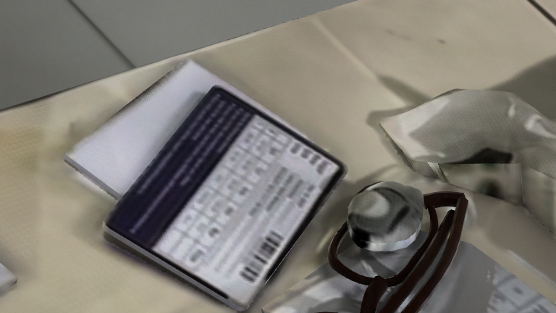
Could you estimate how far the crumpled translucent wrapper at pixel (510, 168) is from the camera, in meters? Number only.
0.703
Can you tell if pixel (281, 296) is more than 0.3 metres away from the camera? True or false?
True
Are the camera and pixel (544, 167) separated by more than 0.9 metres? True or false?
False
